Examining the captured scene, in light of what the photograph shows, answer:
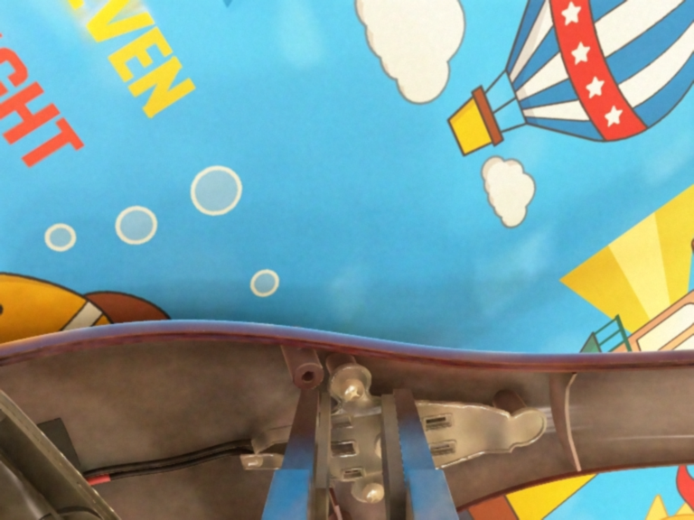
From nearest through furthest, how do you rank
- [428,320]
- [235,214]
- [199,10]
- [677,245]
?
1. [199,10]
2. [235,214]
3. [428,320]
4. [677,245]

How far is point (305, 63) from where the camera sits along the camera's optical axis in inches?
7.81

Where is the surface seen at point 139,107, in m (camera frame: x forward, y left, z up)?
(0.187, 0.048, 0.035)

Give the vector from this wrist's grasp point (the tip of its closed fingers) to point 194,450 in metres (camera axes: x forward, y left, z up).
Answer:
(0.024, 0.043, -0.013)

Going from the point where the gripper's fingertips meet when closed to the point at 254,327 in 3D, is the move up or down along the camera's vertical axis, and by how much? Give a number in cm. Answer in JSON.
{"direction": "up", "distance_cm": 2.3}

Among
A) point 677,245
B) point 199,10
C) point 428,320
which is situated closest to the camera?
point 199,10

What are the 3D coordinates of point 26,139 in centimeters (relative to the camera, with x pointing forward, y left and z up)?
(18.1, 7.2, 2.7)

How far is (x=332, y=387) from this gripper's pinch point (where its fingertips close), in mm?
10

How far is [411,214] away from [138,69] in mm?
84

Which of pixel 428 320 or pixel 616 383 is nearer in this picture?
pixel 616 383

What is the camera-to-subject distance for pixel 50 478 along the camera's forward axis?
157 mm

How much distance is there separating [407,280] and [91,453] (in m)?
0.099

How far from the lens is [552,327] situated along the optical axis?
26.5cm

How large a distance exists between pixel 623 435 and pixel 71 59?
0.161 m

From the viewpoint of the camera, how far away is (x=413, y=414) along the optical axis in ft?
0.589

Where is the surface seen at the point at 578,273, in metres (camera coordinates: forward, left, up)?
(0.260, -0.075, -0.004)

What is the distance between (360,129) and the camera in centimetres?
21.1

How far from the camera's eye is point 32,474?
0.157 meters

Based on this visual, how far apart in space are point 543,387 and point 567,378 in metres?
0.015

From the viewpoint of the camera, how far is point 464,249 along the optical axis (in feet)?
0.783

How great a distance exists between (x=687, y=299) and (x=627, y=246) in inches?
1.55

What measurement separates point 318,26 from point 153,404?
104 mm

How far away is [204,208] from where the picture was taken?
20.3 cm

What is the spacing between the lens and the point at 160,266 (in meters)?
0.205

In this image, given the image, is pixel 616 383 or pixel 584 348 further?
pixel 584 348

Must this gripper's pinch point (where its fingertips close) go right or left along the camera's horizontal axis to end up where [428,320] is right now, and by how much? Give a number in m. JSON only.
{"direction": "right", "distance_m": 0.023}

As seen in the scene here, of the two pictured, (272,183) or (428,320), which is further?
(428,320)
